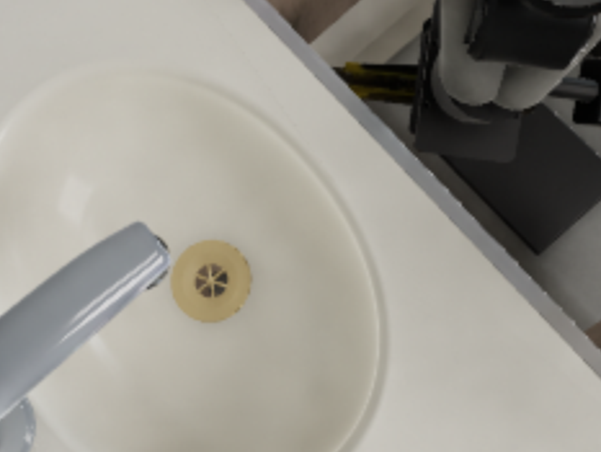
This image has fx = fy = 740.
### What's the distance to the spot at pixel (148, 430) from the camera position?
Relative to the camera, the spot at pixel (148, 430) sits at a depth of 473 millimeters.

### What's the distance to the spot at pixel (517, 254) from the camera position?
Relative to the camera, the spot at pixel (517, 254) sits at a depth of 970 millimeters.

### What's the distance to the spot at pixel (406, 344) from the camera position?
Relative to the camera, the spot at pixel (406, 344) sits at a depth of 403 millimeters.

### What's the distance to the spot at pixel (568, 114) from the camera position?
Relative to the camera, the spot at pixel (568, 114) sits at a depth of 988 millimeters.

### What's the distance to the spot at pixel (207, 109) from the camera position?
Relative to the camera, the spot at pixel (207, 109) sits at a depth of 483 millimeters.

